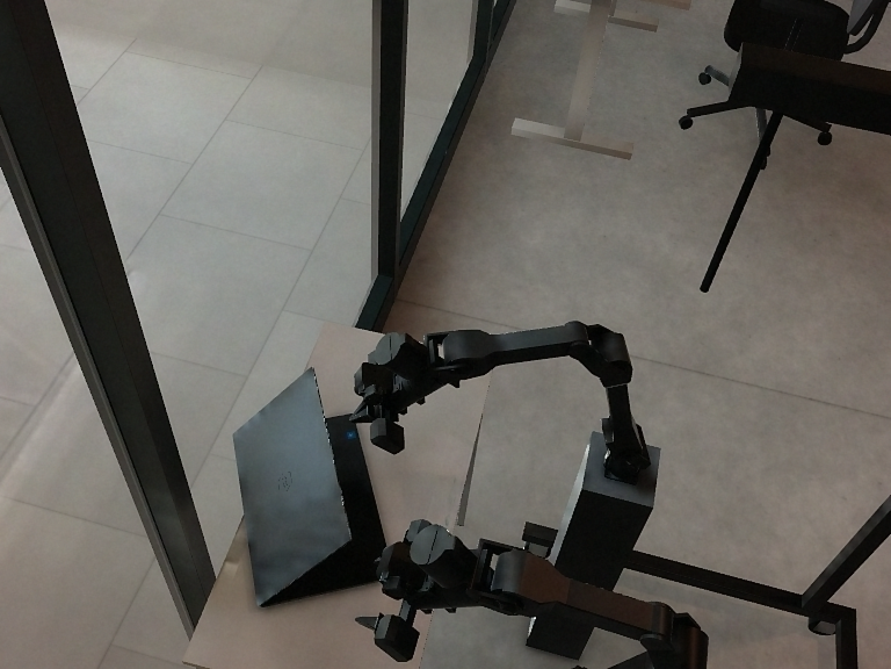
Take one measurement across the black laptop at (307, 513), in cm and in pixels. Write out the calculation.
Physical span ≈ 38.9 cm
Endpoints: (281, 392), (325, 593)
Span in pixels = √((325 − 281)² + (593 − 392)²) = 206 px
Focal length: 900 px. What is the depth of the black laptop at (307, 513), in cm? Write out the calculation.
Distance = focal length × physical span / span in pixels = 900 × 38.9 / 206 = 170.0 cm
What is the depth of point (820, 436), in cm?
285.5
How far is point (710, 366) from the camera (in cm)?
300.8
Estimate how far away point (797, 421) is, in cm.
288.7
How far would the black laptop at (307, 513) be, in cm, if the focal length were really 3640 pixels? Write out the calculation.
Distance = focal length × physical span / span in pixels = 3640 × 38.9 / 206 = 687.4 cm
